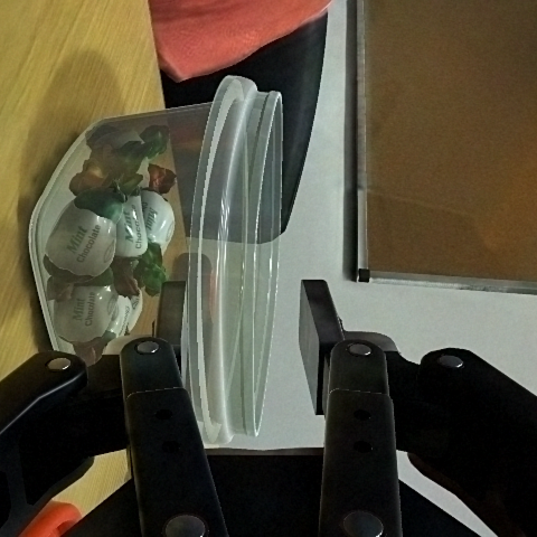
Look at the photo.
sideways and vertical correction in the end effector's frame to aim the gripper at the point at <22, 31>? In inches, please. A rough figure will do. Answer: 3 inches left, 3 inches up
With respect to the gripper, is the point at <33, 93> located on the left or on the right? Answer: left
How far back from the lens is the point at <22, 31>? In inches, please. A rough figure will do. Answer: 8 inches
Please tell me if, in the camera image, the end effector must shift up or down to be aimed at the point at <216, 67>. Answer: up
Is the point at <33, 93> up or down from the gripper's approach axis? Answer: up
